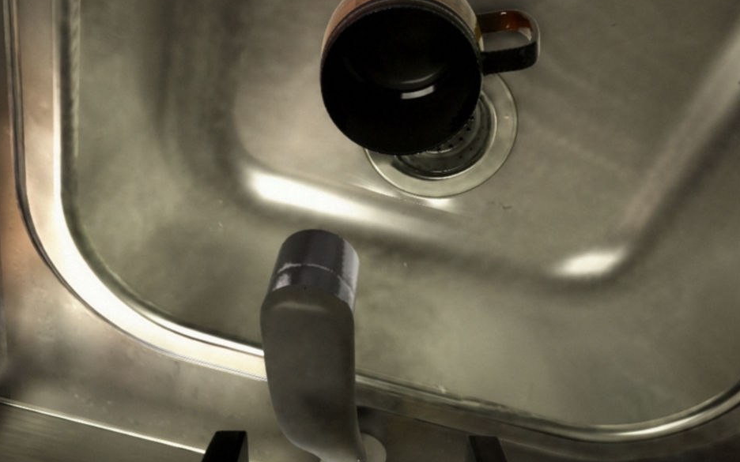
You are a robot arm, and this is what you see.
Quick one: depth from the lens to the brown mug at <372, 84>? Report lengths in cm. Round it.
39 centimeters
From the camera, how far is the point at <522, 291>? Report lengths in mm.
463 millimeters
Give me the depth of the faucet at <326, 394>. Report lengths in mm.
155 millimeters
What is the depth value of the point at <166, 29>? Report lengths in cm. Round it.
34 centimeters
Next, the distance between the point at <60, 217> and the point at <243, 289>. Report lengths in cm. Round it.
13 centimeters
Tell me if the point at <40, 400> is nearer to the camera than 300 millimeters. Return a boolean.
false
